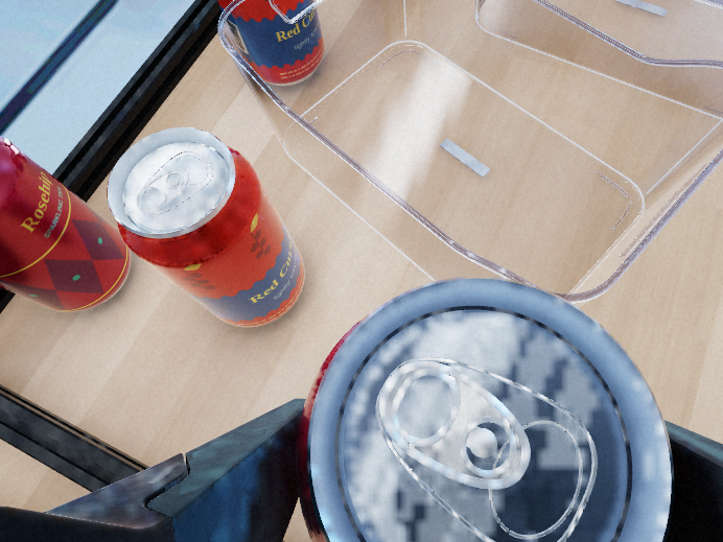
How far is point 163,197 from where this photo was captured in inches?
8.13

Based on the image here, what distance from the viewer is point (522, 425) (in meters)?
0.073

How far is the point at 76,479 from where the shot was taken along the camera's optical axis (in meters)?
0.262

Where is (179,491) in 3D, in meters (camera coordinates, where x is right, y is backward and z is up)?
(-0.023, -0.062, -0.028)

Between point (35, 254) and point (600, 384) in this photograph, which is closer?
point (600, 384)

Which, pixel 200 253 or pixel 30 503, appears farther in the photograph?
pixel 30 503

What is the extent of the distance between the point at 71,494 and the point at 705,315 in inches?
15.32

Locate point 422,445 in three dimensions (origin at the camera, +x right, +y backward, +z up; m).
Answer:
(0.010, -0.072, -0.027)

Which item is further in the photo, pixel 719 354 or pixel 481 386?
pixel 719 354

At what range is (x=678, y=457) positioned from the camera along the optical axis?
0.250 ft

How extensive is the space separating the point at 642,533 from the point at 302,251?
0.905ft

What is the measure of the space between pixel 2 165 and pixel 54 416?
0.150 m

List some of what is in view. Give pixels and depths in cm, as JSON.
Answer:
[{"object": "clear plastic bin", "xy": [507, 78], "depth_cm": 33.7}]

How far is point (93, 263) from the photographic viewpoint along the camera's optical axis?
29.0cm

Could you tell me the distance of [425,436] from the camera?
0.074 metres

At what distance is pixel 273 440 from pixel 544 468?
0.044m

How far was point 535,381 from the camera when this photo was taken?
76mm

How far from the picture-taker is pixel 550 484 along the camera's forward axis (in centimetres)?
6.9
